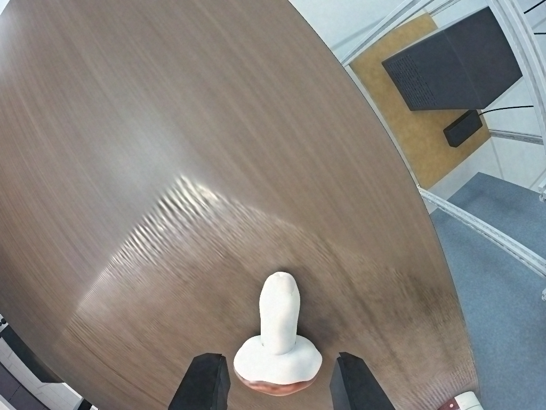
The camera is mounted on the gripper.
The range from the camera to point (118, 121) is 4.8 inches.
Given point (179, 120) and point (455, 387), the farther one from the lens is point (455, 387).
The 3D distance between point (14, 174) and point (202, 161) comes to 6.5 inches.
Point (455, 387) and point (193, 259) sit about 12.8 inches from each other.
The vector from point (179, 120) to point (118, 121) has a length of 1.5 inches.
